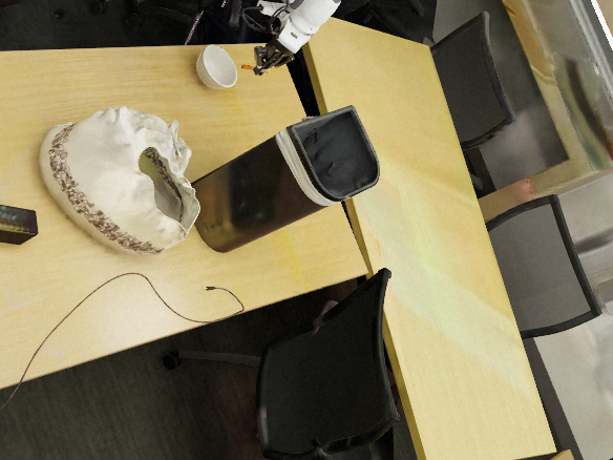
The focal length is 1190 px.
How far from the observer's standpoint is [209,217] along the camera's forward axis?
3033 mm

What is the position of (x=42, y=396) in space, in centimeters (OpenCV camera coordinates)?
(-76.8, 48.5, 342.8)

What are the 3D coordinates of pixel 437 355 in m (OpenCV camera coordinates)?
(0.399, 0.384, 3.686)

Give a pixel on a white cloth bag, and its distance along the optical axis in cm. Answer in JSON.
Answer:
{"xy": [93, 180], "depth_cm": 265.8}

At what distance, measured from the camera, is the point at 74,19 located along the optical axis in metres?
4.110

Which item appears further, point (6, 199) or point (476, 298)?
point (476, 298)

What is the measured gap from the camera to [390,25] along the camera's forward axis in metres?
4.845

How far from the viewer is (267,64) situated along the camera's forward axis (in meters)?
3.236

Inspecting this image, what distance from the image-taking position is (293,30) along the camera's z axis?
3.104 meters

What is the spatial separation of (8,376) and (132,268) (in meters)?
0.488

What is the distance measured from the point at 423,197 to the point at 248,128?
82.7 centimetres

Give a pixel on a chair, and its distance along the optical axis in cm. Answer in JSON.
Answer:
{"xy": [340, 445], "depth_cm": 318.3}

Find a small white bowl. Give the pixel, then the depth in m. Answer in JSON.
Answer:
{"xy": [211, 64], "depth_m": 3.347}

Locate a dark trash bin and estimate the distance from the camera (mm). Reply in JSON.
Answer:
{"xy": [226, 213], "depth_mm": 3000}

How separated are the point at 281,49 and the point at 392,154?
86.8 centimetres

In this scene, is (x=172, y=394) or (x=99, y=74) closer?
(x=99, y=74)

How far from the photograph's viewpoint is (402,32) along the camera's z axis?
486.1 centimetres

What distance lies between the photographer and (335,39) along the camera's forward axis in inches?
154.63

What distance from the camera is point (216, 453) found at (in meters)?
3.882

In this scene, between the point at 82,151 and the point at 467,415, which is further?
the point at 467,415

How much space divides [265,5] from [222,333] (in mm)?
1365
